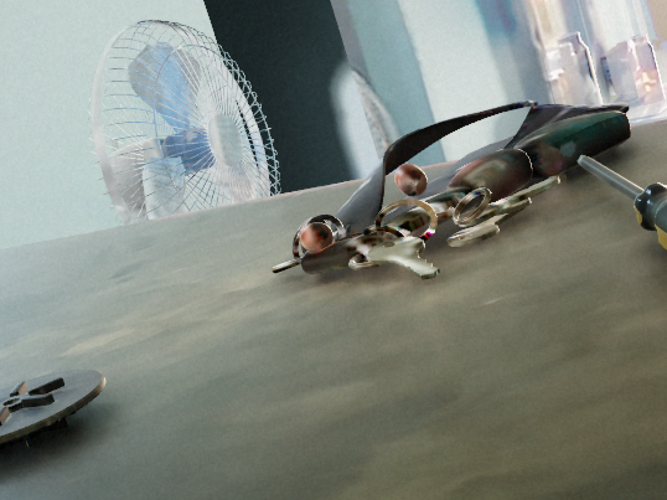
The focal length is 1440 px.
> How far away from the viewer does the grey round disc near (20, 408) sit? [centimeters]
44.0
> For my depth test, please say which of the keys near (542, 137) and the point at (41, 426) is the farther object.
keys near (542, 137)
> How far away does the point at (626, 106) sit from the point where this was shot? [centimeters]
62.0
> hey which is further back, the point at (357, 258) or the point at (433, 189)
point at (433, 189)
